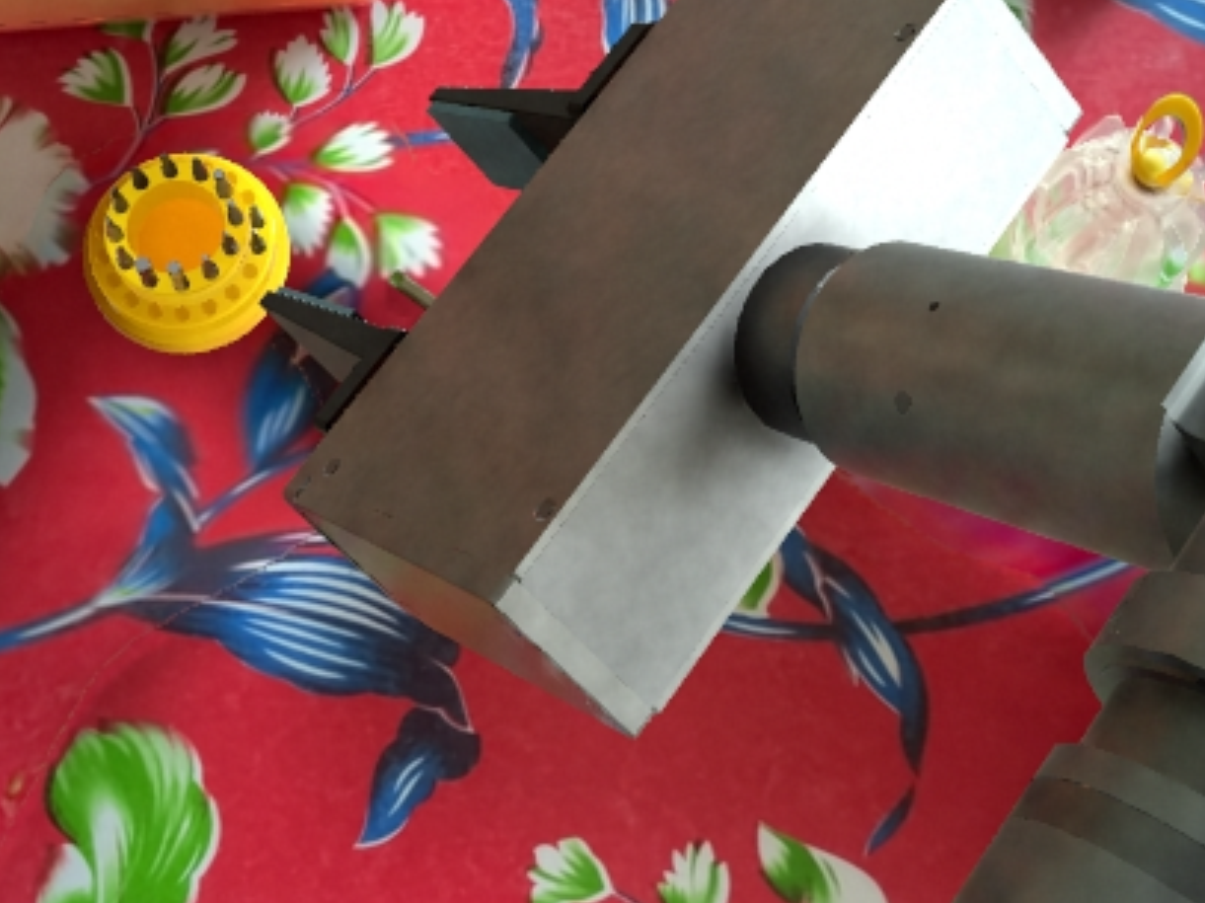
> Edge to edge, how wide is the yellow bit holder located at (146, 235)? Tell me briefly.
Maybe 2.2 inches.
